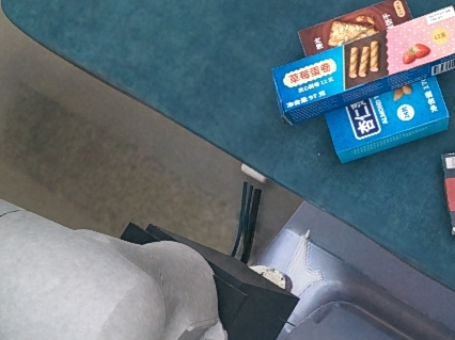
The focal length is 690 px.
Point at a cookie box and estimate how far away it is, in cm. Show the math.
Position in the image: (425, 109)
Edges: (332, 138), (444, 101)
Size in pixels = sqrt((444 - 332)^2 + (138 - 101)^2) = 118 px
True size: about 13.2 cm
Depth = focal length * true size / size in pixels = 690 * 13.2 / 118 = 77.2 cm
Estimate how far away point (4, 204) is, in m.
0.49
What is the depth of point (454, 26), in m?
0.74
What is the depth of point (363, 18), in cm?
80.7
